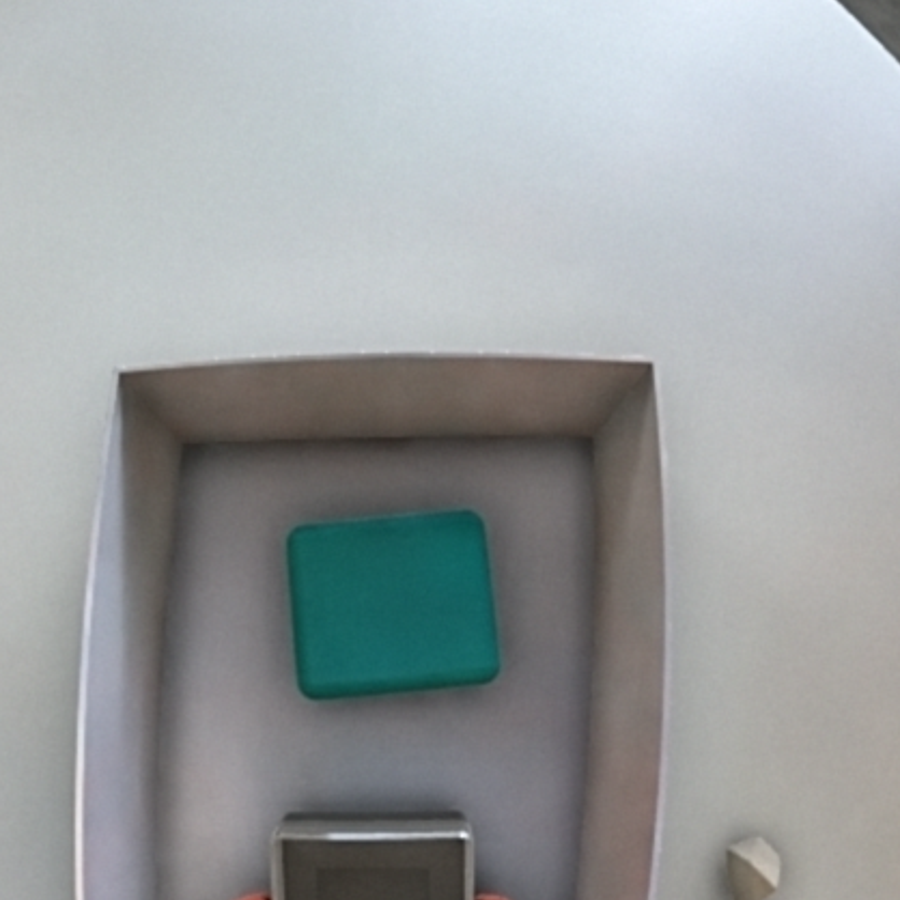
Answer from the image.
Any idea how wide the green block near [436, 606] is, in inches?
1.8 in

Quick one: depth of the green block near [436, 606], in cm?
16.2 cm

